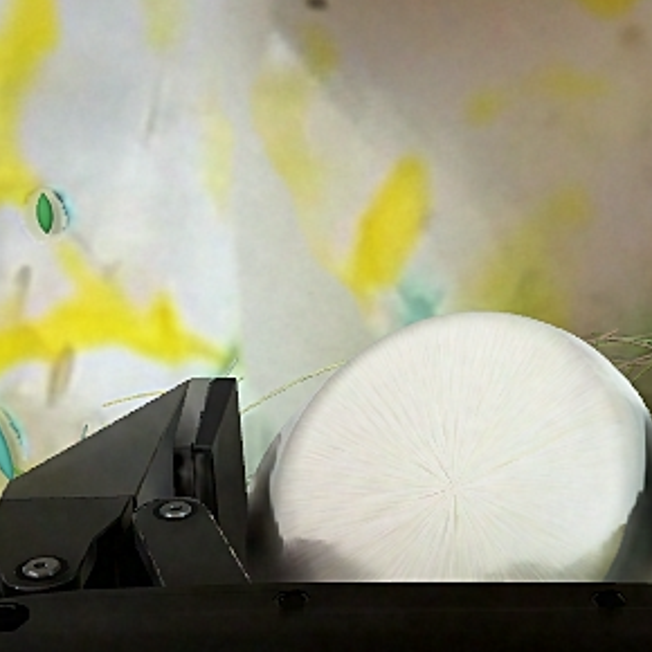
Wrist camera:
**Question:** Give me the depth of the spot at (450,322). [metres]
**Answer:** 0.188

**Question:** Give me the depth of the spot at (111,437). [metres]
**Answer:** 0.189

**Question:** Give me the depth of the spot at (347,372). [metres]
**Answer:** 0.188

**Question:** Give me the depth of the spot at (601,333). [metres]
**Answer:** 0.267

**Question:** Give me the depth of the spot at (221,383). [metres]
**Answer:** 0.211

